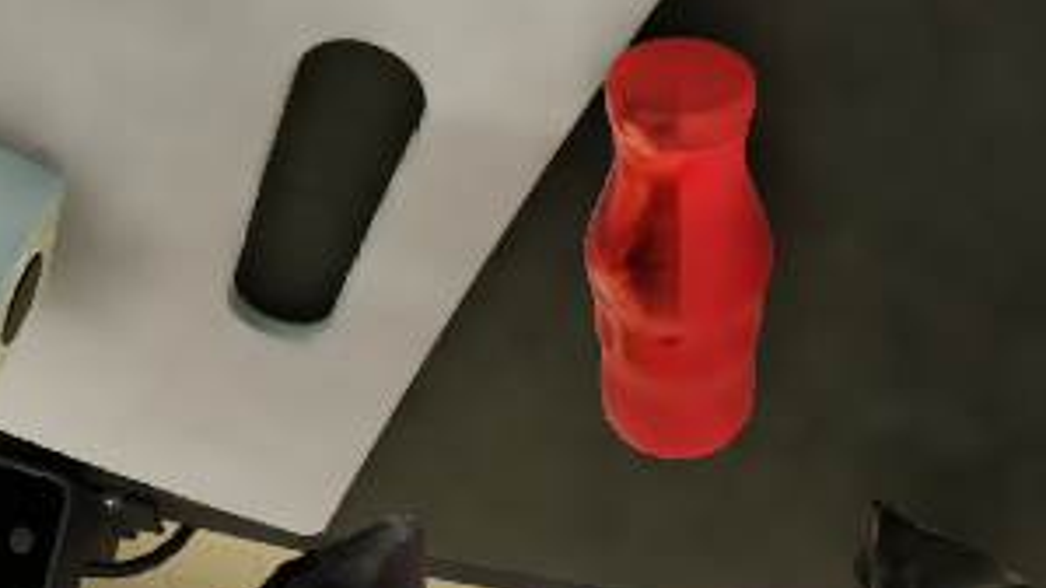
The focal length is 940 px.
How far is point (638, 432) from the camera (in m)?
0.170
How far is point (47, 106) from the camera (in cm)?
13.6
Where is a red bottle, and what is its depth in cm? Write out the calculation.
Pixel: (641, 253)
Edge pixels: (594, 292), (761, 292)
Size in the image = 761 - 594 = 167 px
True size ~ 2.6 cm
Distance from the camera = focal length * true size / size in the image = 940 * 2.6 / 167 = 14.6 cm
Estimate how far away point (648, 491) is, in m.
0.248
